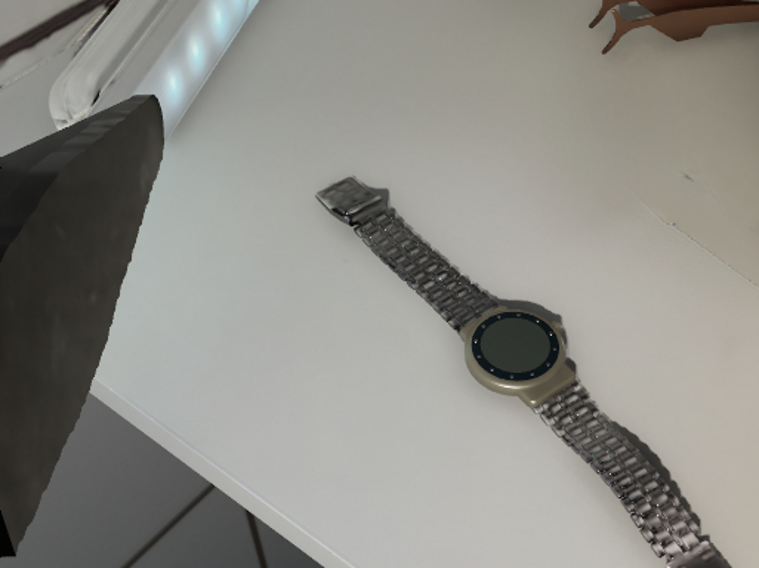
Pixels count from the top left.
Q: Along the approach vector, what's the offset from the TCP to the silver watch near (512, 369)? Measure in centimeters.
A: 15.1 centimeters
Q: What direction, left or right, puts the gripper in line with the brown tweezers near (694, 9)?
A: right
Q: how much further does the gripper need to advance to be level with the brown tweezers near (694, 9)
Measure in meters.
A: 0.337 meters
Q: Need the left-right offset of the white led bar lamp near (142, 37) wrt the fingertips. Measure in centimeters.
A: left by 13.1 centimeters
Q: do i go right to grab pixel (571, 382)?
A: yep
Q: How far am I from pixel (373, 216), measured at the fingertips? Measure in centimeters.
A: 26.6 centimeters
